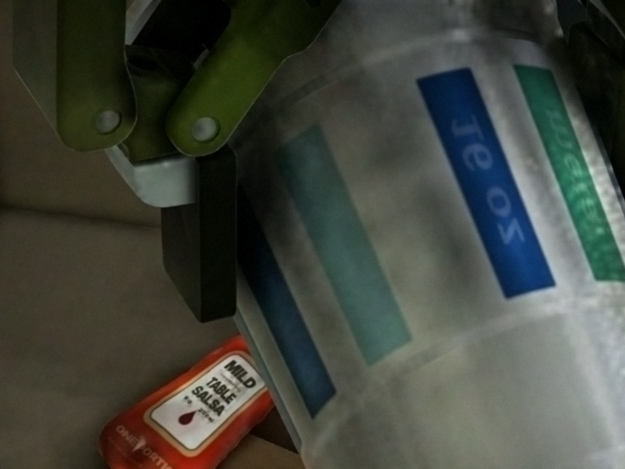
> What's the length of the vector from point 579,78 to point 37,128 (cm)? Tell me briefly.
Approximately 26.5 centimeters.
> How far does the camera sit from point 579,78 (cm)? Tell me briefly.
Estimated at 44.2 centimeters.
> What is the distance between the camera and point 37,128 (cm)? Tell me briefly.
It's 67.0 centimeters away.
